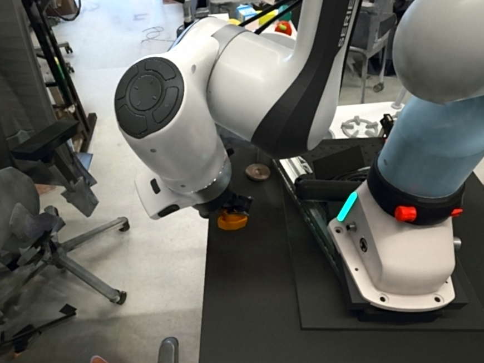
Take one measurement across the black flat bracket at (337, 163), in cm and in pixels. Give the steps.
Physical span ≈ 4.6 cm
Opposite edges: (334, 153), (341, 173)
Span in pixels = sqrt((341 - 334)^2 + (173 - 153)^2) = 21 px
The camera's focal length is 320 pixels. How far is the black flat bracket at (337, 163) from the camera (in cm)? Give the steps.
Distance = focal length * physical span / span in pixels = 320 * 4.6 / 21 = 70.1 cm
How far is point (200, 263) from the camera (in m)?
1.445
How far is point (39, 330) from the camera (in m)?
1.262
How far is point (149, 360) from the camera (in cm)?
119.9
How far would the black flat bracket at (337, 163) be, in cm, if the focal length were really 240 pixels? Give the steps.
Distance = focal length * physical span / span in pixels = 240 * 4.6 / 21 = 52.6 cm
